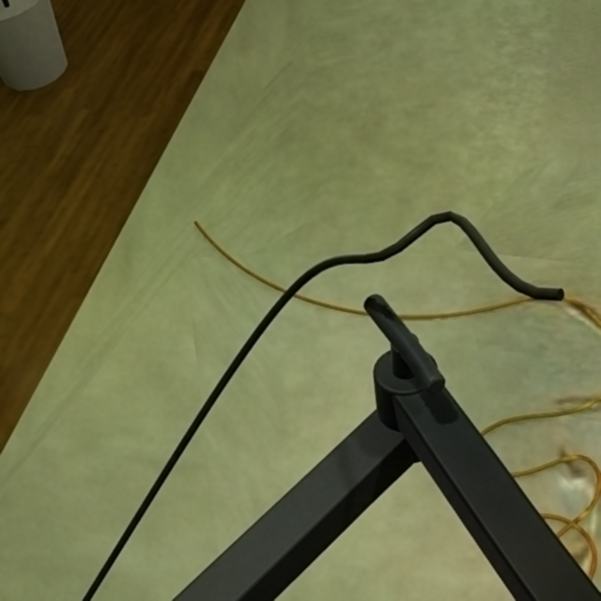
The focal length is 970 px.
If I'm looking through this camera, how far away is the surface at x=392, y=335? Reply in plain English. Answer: The depth of the surface at x=392, y=335 is 37.0 centimeters.
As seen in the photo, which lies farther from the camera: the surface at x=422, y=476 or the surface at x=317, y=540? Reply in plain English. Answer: Seen from the camera, of the surface at x=422, y=476 and the surface at x=317, y=540 the further one is the surface at x=422, y=476.
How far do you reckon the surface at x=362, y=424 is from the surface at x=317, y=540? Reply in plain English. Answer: The vector from the surface at x=362, y=424 to the surface at x=317, y=540 has a length of 5.1 centimeters.
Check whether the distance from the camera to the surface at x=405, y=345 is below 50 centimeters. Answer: Yes
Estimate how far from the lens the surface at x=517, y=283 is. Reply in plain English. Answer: The surface at x=517, y=283 sits 29.4 centimeters from the camera.
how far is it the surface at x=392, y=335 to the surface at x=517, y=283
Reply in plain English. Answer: Straight-line distance, the surface at x=392, y=335 to the surface at x=517, y=283: 8.4 centimeters.
